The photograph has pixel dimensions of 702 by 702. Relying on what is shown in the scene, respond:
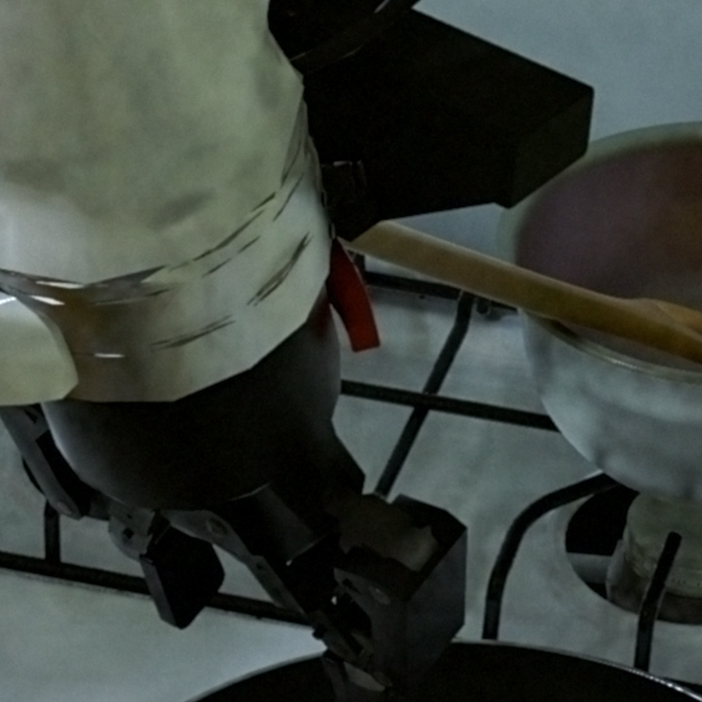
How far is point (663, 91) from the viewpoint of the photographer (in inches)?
57.60

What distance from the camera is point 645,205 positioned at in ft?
4.431

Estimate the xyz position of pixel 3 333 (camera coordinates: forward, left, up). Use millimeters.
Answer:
(773, 78, 4)

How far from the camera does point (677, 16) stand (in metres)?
1.441

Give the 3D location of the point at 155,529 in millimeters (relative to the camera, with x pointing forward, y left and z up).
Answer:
(917, 52, -48)

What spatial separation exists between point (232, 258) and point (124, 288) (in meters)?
0.026

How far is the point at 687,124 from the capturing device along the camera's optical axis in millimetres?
1343

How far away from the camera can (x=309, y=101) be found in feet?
2.750

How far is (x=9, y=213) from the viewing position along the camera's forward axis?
74.9 centimetres

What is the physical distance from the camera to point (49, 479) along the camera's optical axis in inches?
36.59

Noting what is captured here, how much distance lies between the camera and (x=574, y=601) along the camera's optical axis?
1.326 m

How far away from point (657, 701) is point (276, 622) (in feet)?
0.626
